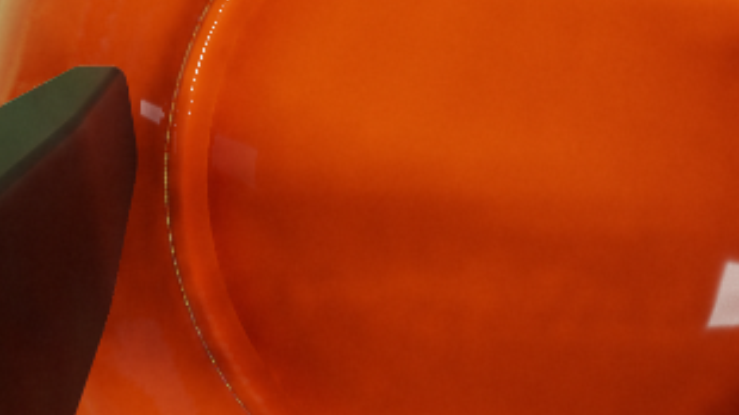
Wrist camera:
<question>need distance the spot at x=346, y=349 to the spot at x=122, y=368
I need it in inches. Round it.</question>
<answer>1</answer>
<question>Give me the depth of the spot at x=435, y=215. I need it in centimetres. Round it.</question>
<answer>11</answer>
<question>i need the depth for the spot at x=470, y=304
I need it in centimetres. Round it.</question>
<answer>11</answer>
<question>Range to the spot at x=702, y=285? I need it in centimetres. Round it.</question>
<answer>11</answer>
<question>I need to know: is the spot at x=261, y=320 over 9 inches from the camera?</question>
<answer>Nope.</answer>
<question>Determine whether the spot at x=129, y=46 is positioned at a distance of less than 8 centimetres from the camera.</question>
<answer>Nope.</answer>
